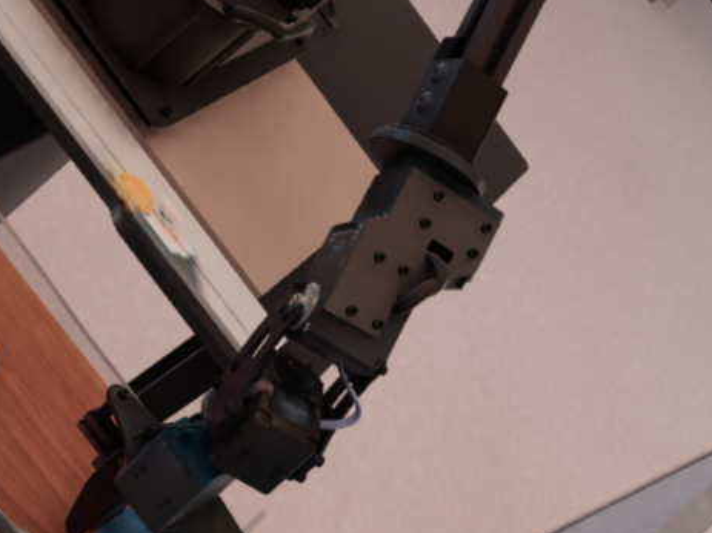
### Can you tell how far the point at [488, 297] is from the camera, in inches?
104.1

### Can you tell how far the point at [103, 300] is from the camera, in inches?
76.0

### Can you tell how far the point at [271, 42] is from the camera, in inches?
40.4

### Can you tell how far the point at [494, 28] is from the camera, in inches?
24.6

